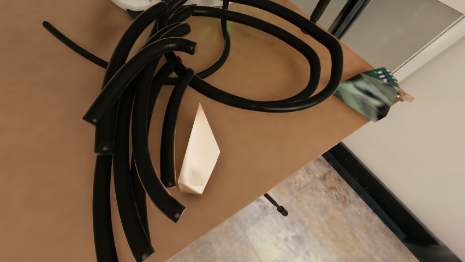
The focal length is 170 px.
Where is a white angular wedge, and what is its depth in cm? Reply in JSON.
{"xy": [201, 161], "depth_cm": 11.6}
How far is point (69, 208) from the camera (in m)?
0.13
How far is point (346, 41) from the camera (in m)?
0.37
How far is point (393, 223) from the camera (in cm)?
93.2
